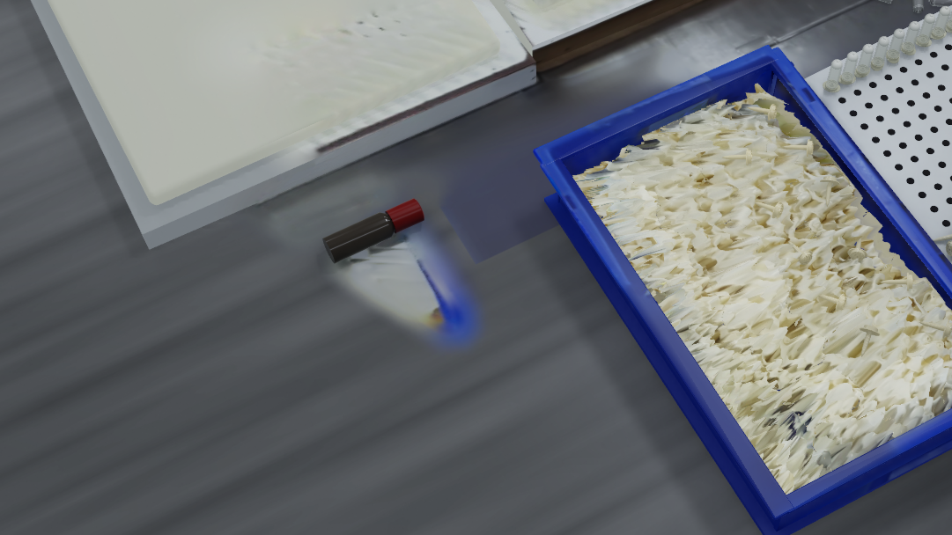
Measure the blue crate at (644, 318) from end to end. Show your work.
True size: about 55.8 cm
Opposite edges: (663, 91), (911, 470)
Size in pixels = sqrt((911 - 663)^2 + (470 - 91)^2) = 453 px
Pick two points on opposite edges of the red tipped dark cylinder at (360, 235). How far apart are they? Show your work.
True size: about 13.3 cm
Opposite edges: (327, 251), (421, 208)
Size in pixels = sqrt((421 - 327)^2 + (251 - 208)^2) = 103 px
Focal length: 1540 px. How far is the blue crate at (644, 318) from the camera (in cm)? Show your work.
Distance from the camera = focal length * true size / size in pixels = 1540 * 55.8 / 453 = 189.7 cm
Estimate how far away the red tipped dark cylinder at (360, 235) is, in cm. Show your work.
Distance from the camera = focal length * true size / size in pixels = 1540 * 13.3 / 103 = 198.9 cm
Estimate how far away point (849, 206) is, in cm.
190.1
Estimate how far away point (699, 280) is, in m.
1.85
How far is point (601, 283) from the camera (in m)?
1.93
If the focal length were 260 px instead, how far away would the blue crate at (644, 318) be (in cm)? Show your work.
Distance from the camera = focal length * true size / size in pixels = 260 * 55.8 / 453 = 32.0 cm
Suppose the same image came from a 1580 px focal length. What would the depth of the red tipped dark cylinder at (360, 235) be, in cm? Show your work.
Distance from the camera = focal length * true size / size in pixels = 1580 * 13.3 / 103 = 204.0 cm
